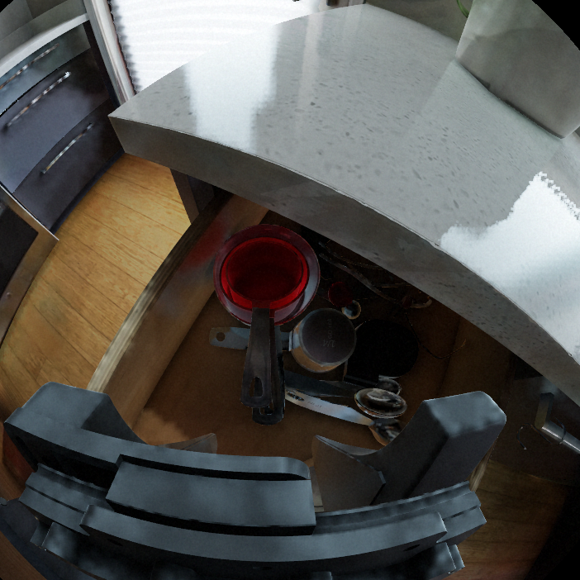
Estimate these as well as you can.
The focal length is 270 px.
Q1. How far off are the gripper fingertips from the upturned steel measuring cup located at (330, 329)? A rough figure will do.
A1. ~10 centimeters.

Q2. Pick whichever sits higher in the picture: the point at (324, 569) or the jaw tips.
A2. The jaw tips.

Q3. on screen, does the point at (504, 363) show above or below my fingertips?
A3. Above.

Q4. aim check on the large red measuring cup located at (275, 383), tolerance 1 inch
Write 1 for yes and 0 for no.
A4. 1

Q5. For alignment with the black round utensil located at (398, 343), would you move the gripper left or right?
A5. Right.

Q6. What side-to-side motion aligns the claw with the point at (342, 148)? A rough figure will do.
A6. Right 4 centimeters.

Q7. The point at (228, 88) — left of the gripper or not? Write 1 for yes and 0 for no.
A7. 1

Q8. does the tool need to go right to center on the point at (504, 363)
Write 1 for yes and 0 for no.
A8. 1

